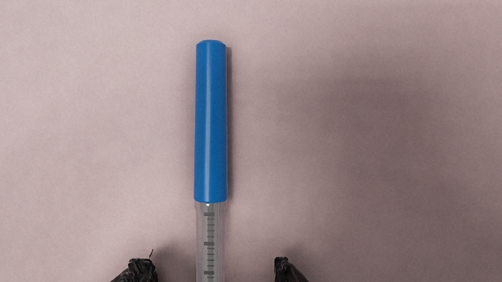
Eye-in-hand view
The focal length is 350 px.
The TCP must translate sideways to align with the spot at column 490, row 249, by 8 cm to the right.
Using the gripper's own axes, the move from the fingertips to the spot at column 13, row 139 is 6 cm to the left, 3 cm up and 2 cm forward.
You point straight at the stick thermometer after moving 0 cm to the right and 3 cm up.
